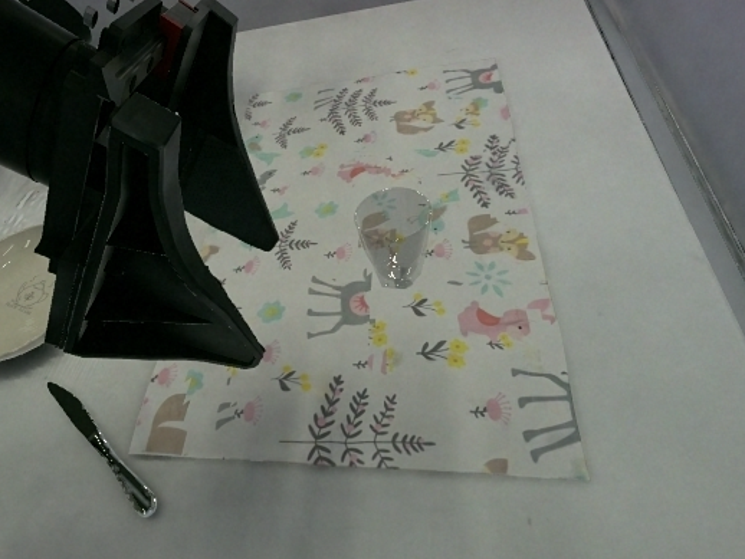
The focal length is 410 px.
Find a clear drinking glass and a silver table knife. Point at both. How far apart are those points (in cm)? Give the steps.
Clear drinking glass: at (406, 213), depth ≈ 35.9 cm
Silver table knife: at (81, 414), depth ≈ 37.3 cm
Difference across the image ≈ 34.6 cm
Depth difference = 37.3 - 35.9 = 1.4 cm
Straight-line distance = sqrt(difference across the image^2 + depth difference^2) = sqrt(34.6^2 + 1.4^2) = 34.6 cm
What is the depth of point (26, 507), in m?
0.338
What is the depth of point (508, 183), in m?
0.427
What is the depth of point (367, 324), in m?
0.368
